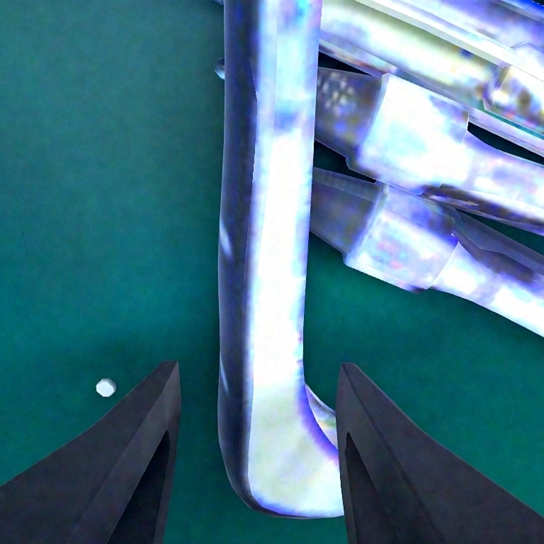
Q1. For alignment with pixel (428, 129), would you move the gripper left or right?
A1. Right

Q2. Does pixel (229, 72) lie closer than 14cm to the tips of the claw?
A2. Yes

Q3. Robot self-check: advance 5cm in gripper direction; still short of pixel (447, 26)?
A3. No

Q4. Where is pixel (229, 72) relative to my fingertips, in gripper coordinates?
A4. 0.5cm left, 6.4cm up, 0.8cm forward

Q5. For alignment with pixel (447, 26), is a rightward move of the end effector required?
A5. Yes

